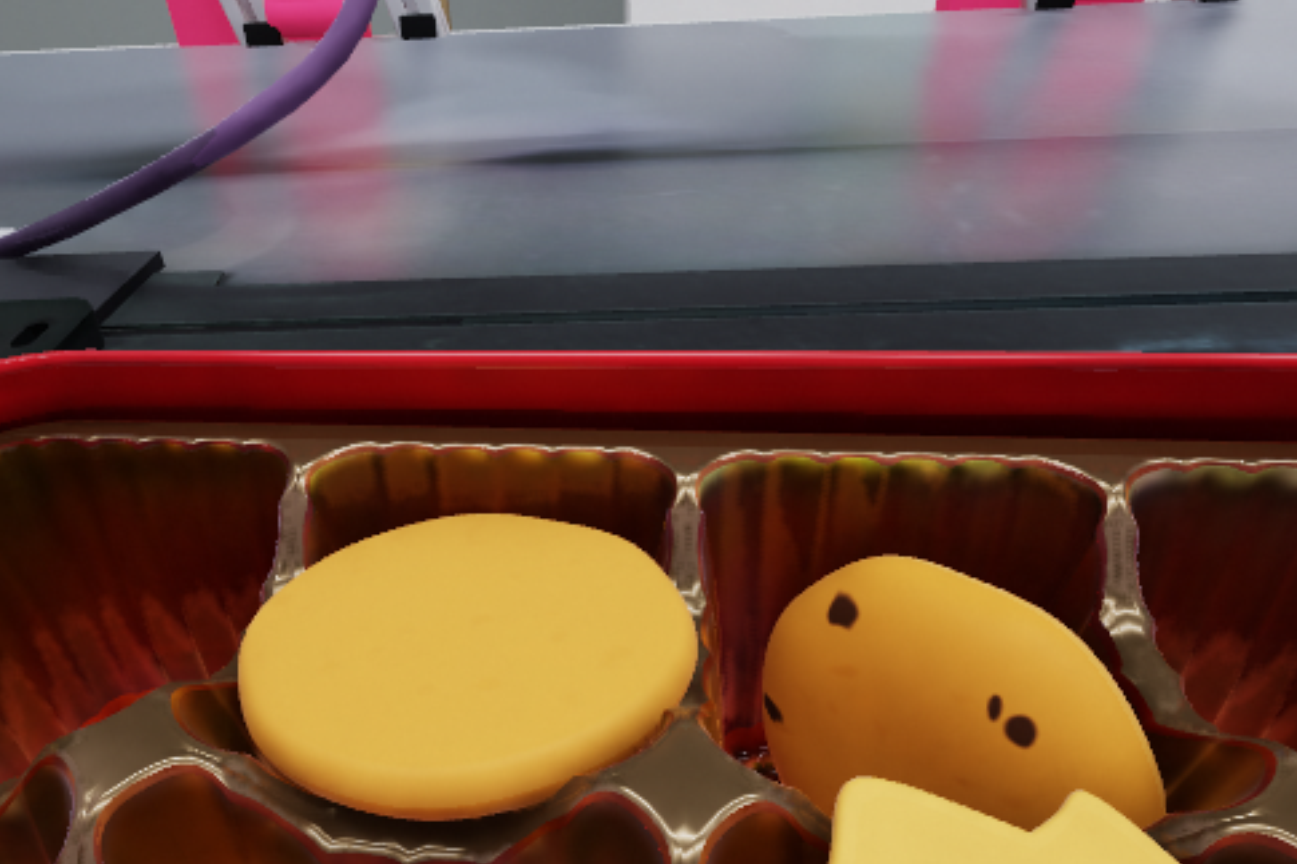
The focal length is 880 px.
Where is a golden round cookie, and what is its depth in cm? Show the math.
Pixel: (434, 664)
Opposite edges: (243, 710), (692, 620)
Size in the image = sqrt((692 - 243)^2 + (710 - 620)^2) = 458 px
True size ≈ 3.9 cm
Distance = focal length * true size / size in the image = 880 * 3.9 / 458 = 7.5 cm
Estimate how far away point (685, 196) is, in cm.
30.7
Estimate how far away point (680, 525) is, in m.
0.09
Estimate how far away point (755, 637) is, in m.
0.11
